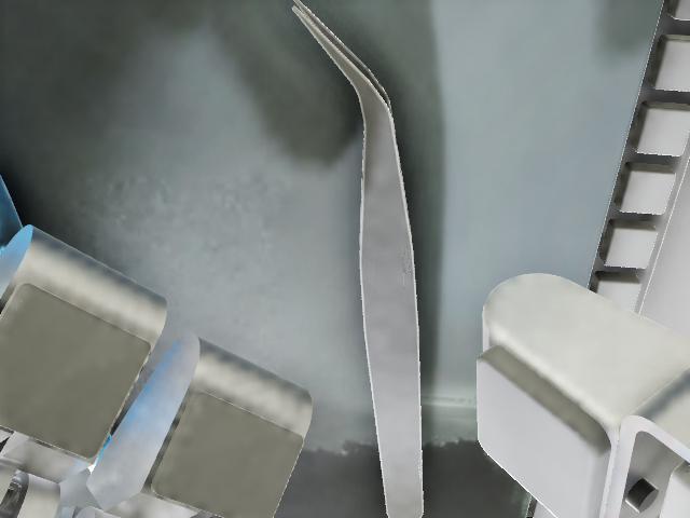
- 6 cm — is the surface at (363, 273) closer than that to the camera?
A. Yes
B. No
- B
- What's the z-distance of the curved tweezers at pixel (381, 253) from the camera?
A. 56.4 cm
B. 13.3 cm
C. 27.4 cm
D. 116.3 cm
- B
- Q: distance between the surface at (206, 212) and the curved tweezers at pixel (381, 253)?
A. 6.6 cm
B. 13.3 cm
C. 3.3 cm
- C
- What depth would a depth sensor at the camera report for the surface at (206, 212)?
A. 7.3 cm
B. 14.0 cm
- B
